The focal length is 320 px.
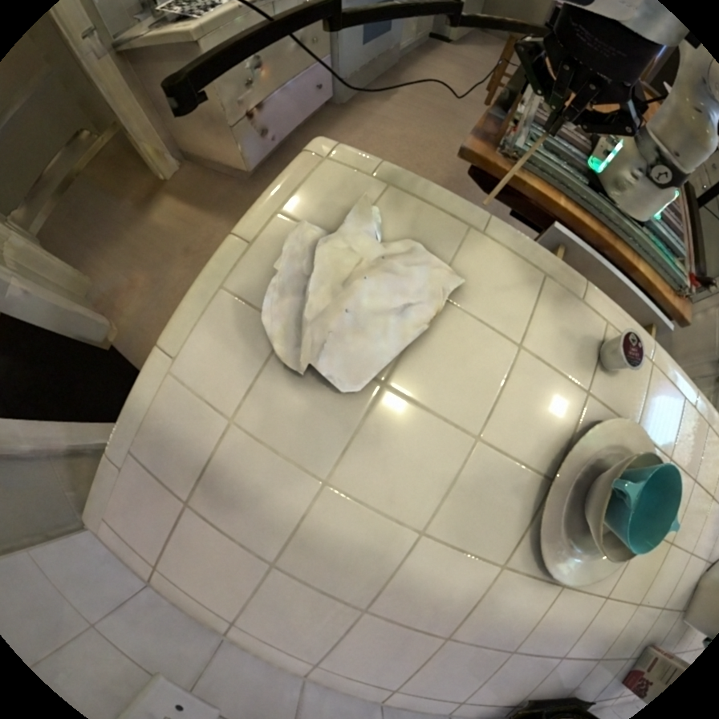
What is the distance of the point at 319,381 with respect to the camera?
0.305m

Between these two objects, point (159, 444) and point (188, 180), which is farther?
point (188, 180)

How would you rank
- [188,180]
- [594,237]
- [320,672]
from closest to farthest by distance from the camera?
[320,672] → [594,237] → [188,180]

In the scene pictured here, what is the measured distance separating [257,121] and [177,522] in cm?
151.2

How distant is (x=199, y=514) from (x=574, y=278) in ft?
1.702

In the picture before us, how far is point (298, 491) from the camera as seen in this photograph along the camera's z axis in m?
0.286

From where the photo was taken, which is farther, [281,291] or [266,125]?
[266,125]

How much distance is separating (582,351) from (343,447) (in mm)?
299

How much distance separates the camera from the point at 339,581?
0.886ft

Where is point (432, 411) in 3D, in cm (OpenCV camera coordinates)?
(7.2, 5.1, 30.2)

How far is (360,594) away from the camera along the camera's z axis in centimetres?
26.8

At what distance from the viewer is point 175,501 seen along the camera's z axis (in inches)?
10.99

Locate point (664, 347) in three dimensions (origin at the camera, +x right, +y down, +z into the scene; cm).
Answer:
(138.3, -4.0, 96.2)

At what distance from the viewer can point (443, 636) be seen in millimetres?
257

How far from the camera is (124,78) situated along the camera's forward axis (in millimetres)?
729

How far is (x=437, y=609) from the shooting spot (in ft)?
0.866

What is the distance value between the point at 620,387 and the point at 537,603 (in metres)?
0.289

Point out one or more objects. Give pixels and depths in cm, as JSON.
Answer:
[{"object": "coffee pod", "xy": [621, 353], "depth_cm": 26.8}, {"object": "crumpled white sheet", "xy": [393, 298], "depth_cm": 29.1}]
